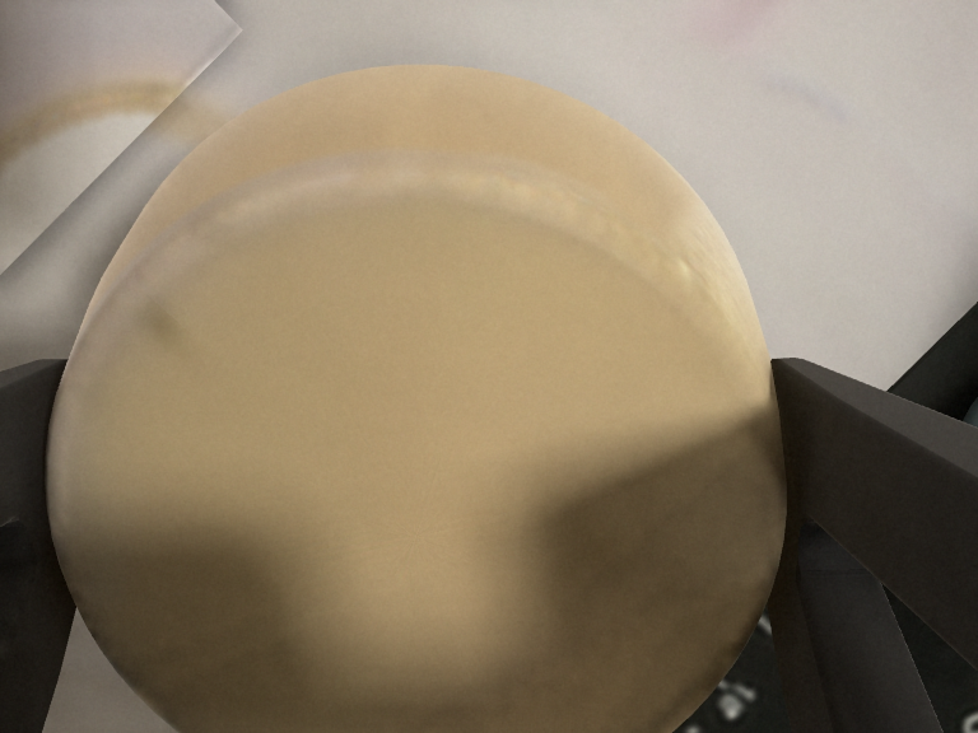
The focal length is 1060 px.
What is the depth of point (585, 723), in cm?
8.5
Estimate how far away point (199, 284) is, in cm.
7.2
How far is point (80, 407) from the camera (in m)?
0.075
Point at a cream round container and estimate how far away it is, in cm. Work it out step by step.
Position in the image: (525, 356)
Edge pixels: (55, 398), (776, 398)
Size in pixels = 776 − 55 = 721 px
Physical size ≈ 5.1 cm
Depth = focal length × physical size / size in pixels = 1060 × 5.1 / 721 = 7.5 cm
